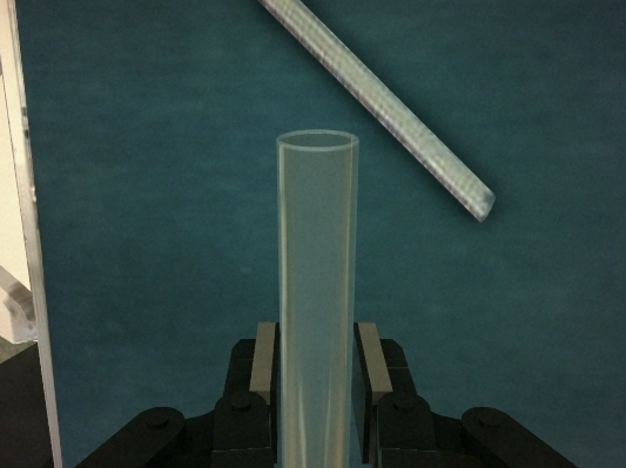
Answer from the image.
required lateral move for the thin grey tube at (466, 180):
right
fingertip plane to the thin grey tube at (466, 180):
13 centimeters
